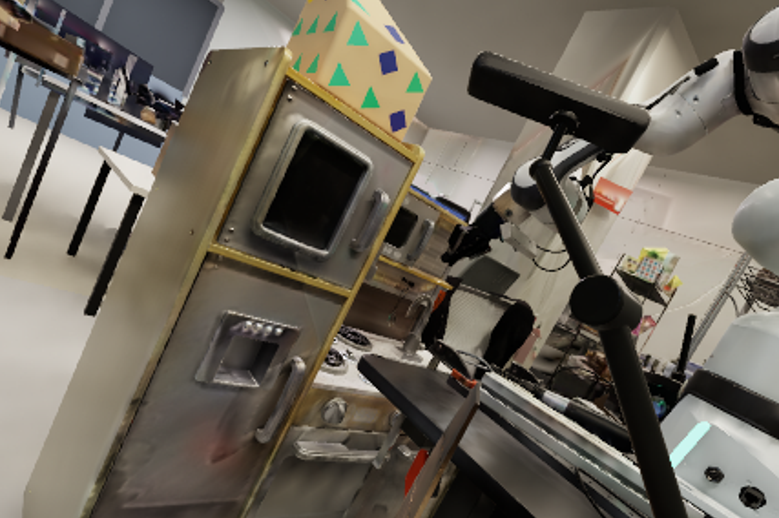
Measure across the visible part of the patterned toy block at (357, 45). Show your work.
True size: about 23.9 cm
Endpoints: (304, 7), (424, 92)
Size in the image = sqrt((424 - 304)^2 + (92 - 7)^2) = 147 px
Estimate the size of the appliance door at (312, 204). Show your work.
True size: about 23.9 cm
Endpoints: (285, 266), (349, 120)
Size in the image = sqrt((349 - 285)^2 + (266 - 120)^2) = 159 px
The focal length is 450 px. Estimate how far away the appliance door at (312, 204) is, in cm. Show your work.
Depth = focal length * true size / size in the image = 450 * 23.9 / 159 = 67.6 cm
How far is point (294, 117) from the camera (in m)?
0.613
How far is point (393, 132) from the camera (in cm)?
71.9
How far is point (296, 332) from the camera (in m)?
0.756
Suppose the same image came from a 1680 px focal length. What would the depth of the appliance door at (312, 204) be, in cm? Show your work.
Depth = focal length * true size / size in the image = 1680 * 23.9 / 159 = 252.5 cm
